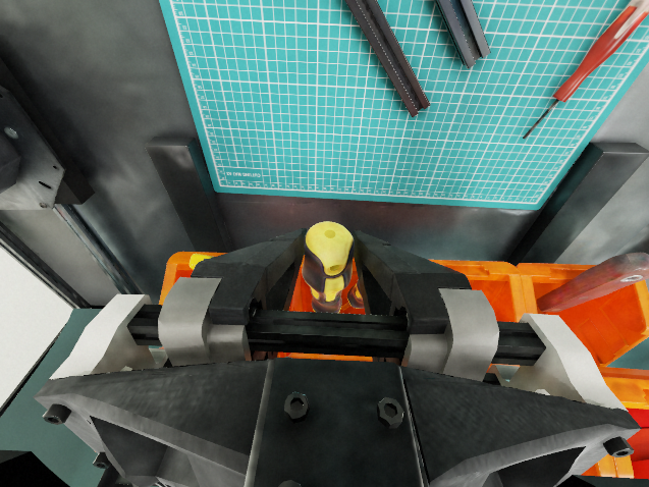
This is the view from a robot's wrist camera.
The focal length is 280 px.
Camera-to-black stand at (566, 204) range? ~34.7 centimeters
Please report the distance between the lens and the surface at (598, 473). ~16.2 centimeters
Who's farther from the camera here, the surface at (372, 310) or the surface at (109, 484)? the surface at (109, 484)
From this vantage point, how far off is the surface at (587, 380)? ~7.6 centimeters
dist the surface at (372, 310) to the black stand at (566, 204)? ~36.7 centimeters
